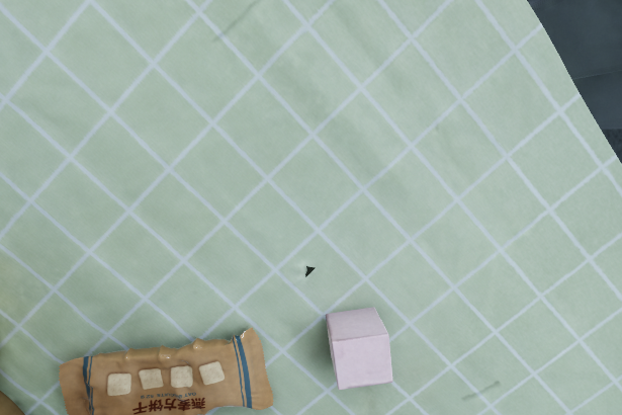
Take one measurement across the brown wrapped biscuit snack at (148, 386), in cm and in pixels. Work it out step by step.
Actual size ≈ 13.9 cm
Opposite edges: (63, 400), (265, 367)
Apparent size = √((265 - 63)² + (400 - 367)²) = 205 px
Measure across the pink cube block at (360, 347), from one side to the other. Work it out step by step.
Actual size ≈ 3.5 cm
Opposite edges: (330, 352), (389, 343)
Apparent size = √((389 - 330)² + (352 - 343)²) = 60 px
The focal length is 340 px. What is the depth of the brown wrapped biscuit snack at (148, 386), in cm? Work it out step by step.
Distance = focal length × actual size / apparent size = 340 × 13.9 / 205 = 23.1 cm
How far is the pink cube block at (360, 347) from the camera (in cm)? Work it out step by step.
Distance = focal length × actual size / apparent size = 340 × 3.5 / 60 = 19.8 cm
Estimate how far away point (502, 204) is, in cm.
22.3
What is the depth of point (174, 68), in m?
0.203
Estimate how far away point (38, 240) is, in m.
0.225
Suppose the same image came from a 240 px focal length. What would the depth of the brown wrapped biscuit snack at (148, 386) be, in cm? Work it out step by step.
Distance = focal length × actual size / apparent size = 240 × 13.9 / 205 = 16.3 cm
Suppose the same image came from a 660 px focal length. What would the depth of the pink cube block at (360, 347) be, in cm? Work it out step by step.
Distance = focal length × actual size / apparent size = 660 × 3.5 / 60 = 38.5 cm
